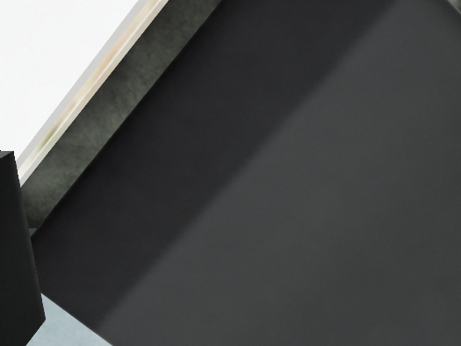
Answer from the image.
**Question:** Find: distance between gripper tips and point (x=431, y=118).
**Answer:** 38 centimetres

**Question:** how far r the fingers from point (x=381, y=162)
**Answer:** 38 centimetres

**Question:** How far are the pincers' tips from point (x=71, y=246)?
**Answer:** 45 centimetres

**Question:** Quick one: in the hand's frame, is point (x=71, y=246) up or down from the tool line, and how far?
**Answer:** 17 centimetres down

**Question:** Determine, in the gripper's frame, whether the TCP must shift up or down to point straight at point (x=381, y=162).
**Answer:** down

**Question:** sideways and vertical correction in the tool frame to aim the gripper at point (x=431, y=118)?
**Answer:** 9 centimetres to the right / 6 centimetres down

